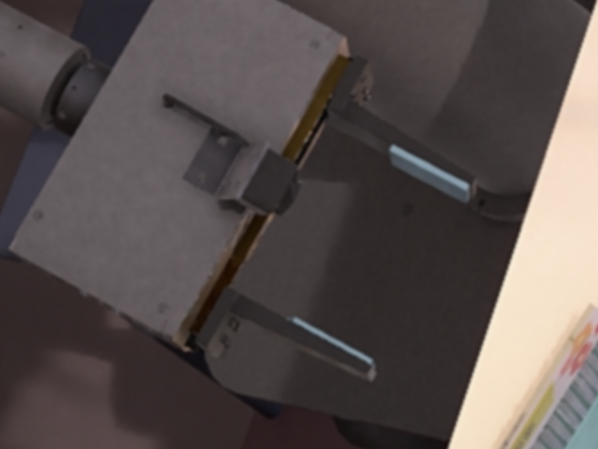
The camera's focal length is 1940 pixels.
Quick one: how much further out is the point at (97,24) than the point at (90,279)? Answer: around 1.11 m
Quick one: how much further out is the point at (105,331) than the point at (367,18)? Answer: around 1.23 m
Quick one: how much further out is the point at (112,360) than the point at (390,52)? Answer: around 1.17 m
Q: distance between the point at (90,279) and the point at (105,331)? Answer: around 1.69 m
